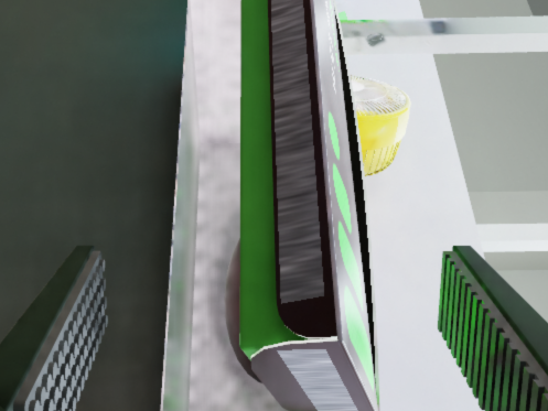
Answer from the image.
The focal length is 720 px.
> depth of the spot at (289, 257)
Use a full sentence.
The distance between the lens and the spot at (289, 257) is 6.2 in.
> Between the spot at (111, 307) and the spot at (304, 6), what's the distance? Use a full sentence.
The spot at (111, 307) and the spot at (304, 6) sit about 4.8 in from each other.
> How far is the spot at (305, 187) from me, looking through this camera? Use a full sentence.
From the viewpoint of this photo, the spot at (305, 187) is 6.5 in away.
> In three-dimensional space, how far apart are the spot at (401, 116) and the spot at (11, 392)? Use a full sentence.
The estimated distance from the spot at (11, 392) to the spot at (401, 116) is 39.4 in.
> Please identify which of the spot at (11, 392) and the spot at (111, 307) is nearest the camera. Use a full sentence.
Of the spot at (11, 392) and the spot at (111, 307), the one in front from the camera's view is the spot at (11, 392).
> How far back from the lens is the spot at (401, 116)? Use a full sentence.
The spot at (401, 116) lies at roughly 42.6 in from the camera.
